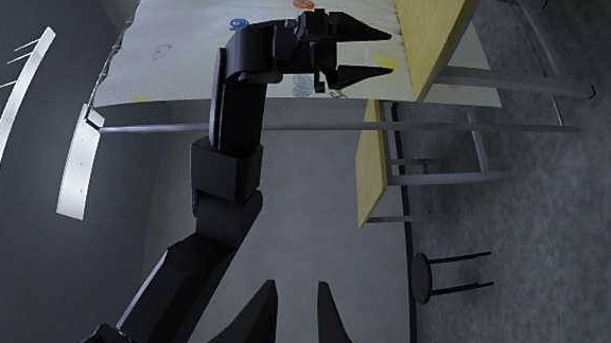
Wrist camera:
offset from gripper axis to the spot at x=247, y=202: 0.120 m left; 0.167 m down
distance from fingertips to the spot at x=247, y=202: 0.370 m
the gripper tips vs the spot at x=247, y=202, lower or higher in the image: lower
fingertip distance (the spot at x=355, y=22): 0.312 m
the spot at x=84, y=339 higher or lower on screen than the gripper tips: lower
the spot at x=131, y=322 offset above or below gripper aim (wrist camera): 0.211 m down
